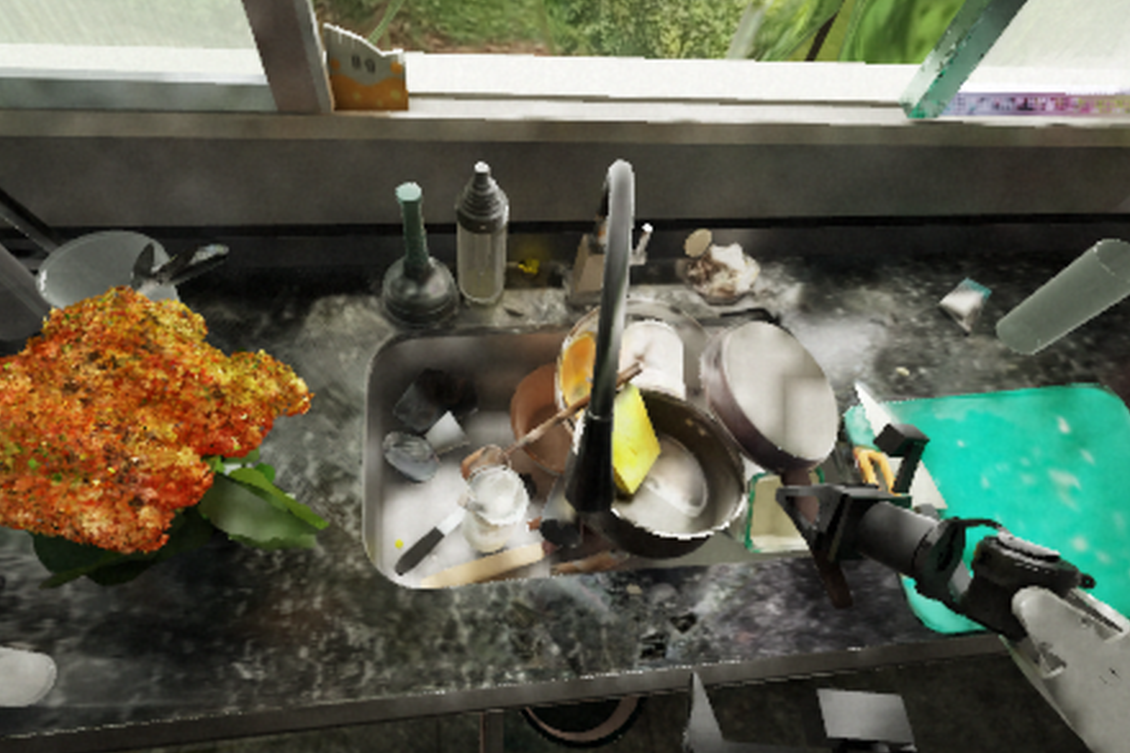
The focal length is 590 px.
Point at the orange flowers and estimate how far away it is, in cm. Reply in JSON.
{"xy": [147, 497], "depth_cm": 37.9}
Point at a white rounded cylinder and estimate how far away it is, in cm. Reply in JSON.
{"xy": [21, 679], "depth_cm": 49.5}
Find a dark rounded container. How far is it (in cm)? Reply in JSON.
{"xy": [407, 301], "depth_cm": 70.7}
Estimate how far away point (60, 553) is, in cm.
44.4
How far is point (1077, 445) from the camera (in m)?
0.731
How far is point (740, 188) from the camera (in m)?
0.749
